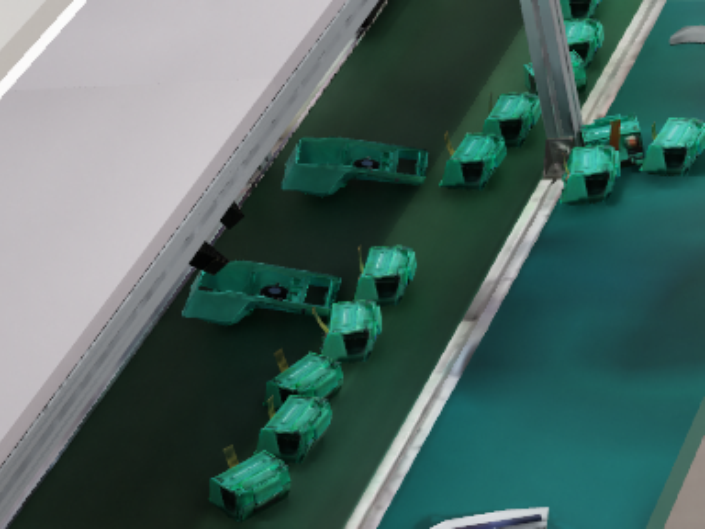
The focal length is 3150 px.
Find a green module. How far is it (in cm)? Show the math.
Location: (349, 327)
Edges: (321, 337), (381, 327)
Size in the image = √((381 - 321)² + (337 - 327)²) = 61 px
Physical size ≈ 7.2 cm
Depth = focal length · physical size / size in the image = 3150 · 7.2 / 61 = 371.8 cm
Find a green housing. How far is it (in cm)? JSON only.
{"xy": [219, 305], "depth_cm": 385.3}
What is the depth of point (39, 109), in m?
3.326
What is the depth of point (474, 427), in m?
3.533
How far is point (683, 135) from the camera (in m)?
3.957
